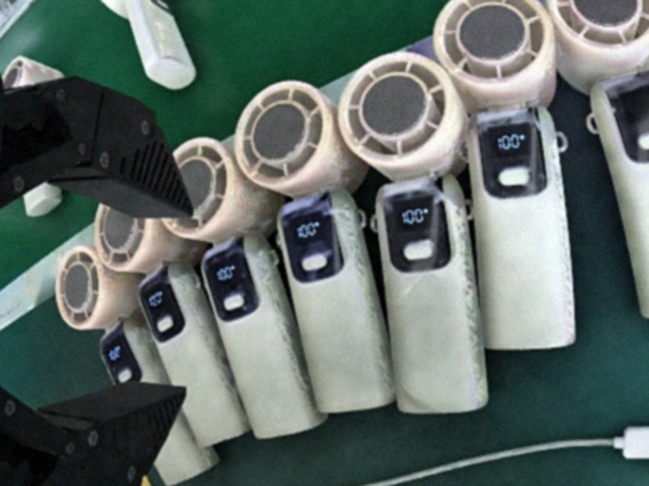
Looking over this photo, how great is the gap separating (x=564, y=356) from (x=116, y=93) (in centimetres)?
21.7

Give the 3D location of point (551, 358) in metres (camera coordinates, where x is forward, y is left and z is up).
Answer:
(0.213, -0.109, -0.055)

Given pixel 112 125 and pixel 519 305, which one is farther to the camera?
pixel 519 305

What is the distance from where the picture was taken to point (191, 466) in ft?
0.87

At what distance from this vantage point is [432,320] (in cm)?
21.0

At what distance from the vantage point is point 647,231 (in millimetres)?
175

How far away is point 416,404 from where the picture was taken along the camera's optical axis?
21.3 cm

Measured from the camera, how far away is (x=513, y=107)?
0.667ft

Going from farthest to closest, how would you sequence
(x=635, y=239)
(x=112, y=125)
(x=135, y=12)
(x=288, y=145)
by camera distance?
(x=135, y=12), (x=288, y=145), (x=635, y=239), (x=112, y=125)

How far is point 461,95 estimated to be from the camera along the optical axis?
0.718 feet

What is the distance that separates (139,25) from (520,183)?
0.30 m

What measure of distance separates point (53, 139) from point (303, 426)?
0.18 m

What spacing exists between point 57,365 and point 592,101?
435 mm

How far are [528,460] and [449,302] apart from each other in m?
0.09

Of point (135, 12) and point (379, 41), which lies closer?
point (379, 41)

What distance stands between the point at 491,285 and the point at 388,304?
0.05 metres

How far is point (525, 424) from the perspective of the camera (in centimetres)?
21.3

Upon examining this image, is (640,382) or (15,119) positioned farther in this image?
(640,382)

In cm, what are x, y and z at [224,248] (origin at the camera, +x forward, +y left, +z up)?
(25.7, 5.3, -0.3)

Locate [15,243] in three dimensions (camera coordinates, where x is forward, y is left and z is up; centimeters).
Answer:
(45.2, 33.1, 0.5)

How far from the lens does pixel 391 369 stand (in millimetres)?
229

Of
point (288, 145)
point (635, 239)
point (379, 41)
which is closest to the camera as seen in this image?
point (635, 239)

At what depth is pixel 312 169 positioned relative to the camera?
8.80 inches
